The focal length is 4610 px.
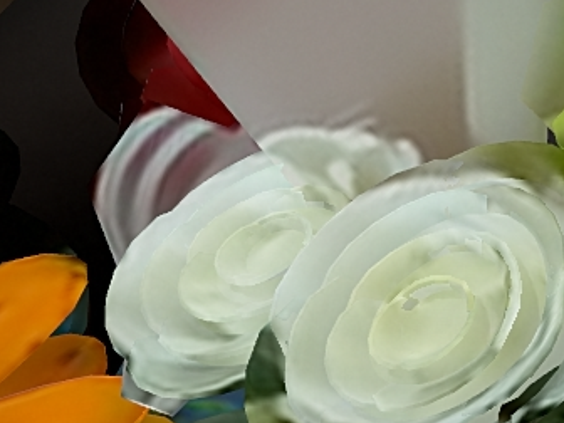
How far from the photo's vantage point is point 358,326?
539 millimetres

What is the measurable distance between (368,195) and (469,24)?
0.110ft

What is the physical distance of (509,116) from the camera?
57.1 cm

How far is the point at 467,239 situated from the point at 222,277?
3.5 centimetres

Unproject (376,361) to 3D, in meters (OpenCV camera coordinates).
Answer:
(0.011, 0.017, 0.533)

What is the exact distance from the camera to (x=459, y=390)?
53.5 cm

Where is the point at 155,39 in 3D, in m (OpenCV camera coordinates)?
(-0.018, -0.024, 0.651)

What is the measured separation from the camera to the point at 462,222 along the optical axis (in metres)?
0.551

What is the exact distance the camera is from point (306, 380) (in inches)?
21.08

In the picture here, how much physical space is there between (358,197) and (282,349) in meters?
0.023

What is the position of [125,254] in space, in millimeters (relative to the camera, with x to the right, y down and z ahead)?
(-19, 5, 571)

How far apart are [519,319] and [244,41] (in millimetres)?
63

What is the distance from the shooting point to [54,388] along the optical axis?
2.005 ft

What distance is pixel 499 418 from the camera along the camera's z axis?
21.03 inches

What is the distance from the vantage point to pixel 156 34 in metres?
0.652

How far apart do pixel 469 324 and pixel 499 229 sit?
0.063 ft

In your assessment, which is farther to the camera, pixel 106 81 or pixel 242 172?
pixel 106 81

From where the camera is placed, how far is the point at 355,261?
1.791 ft
